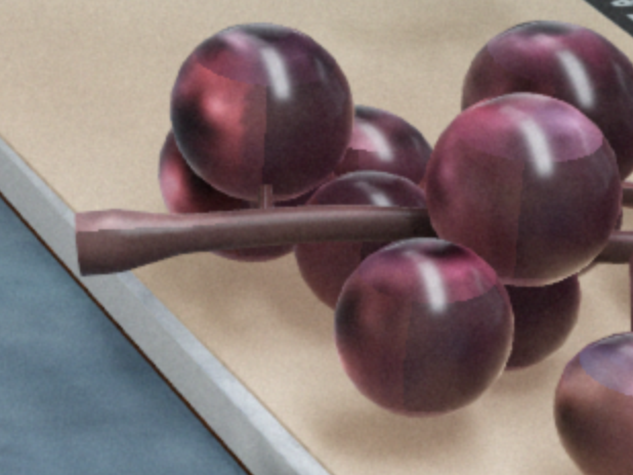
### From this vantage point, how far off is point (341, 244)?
0.587 meters

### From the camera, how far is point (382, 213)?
0.580 meters

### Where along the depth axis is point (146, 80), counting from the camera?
0.661 meters

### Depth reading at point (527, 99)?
0.572 meters

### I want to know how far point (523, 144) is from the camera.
0.565 meters

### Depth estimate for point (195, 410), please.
0.595 meters

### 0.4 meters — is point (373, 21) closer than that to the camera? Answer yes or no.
no

